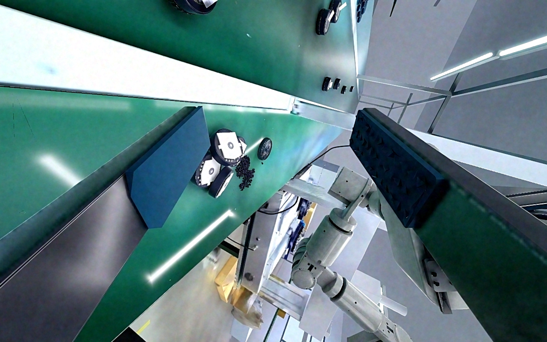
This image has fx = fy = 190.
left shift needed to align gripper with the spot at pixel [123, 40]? yes
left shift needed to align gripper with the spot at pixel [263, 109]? yes
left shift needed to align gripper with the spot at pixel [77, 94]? yes
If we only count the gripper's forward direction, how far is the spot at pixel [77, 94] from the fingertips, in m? 0.05 m
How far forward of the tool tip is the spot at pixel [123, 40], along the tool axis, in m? 0.09 m
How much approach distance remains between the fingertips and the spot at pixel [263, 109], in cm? 30 cm
